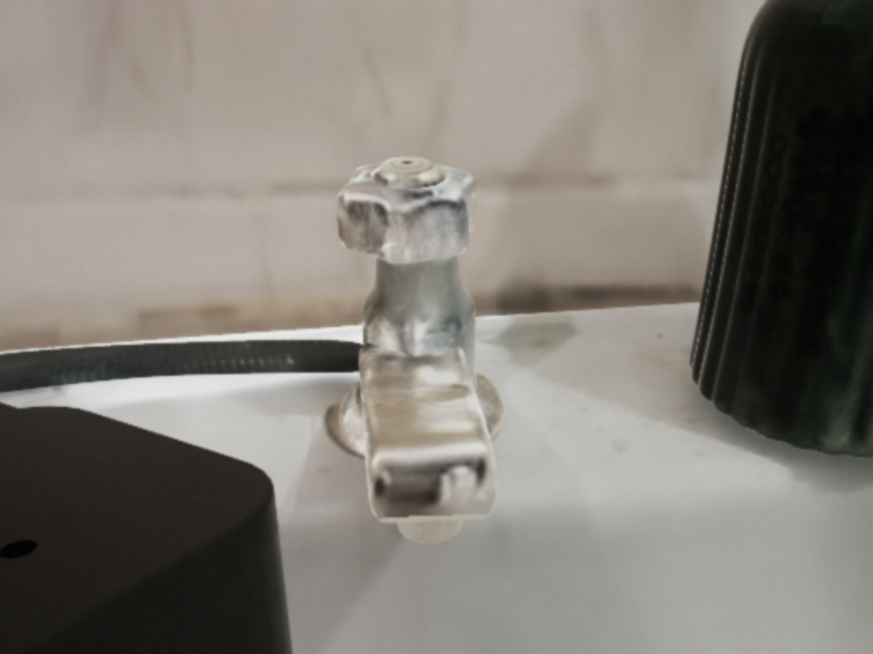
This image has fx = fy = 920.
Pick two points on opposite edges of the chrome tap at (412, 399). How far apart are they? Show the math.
Real size ≈ 4.4 cm
Opposite edges: (343, 399), (502, 399)
Size in the image = 502 - 343 = 159 px
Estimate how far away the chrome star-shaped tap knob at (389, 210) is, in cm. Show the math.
Real size ≈ 3.5 cm
Opposite edges: (335, 210), (478, 210)
Size in the image = 478 - 335 = 143 px
Depth = focal length × real size / size in the image = 920 × 3.5 / 143 = 22.5 cm
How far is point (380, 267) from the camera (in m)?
0.22
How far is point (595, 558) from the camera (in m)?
0.24
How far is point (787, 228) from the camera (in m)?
0.21
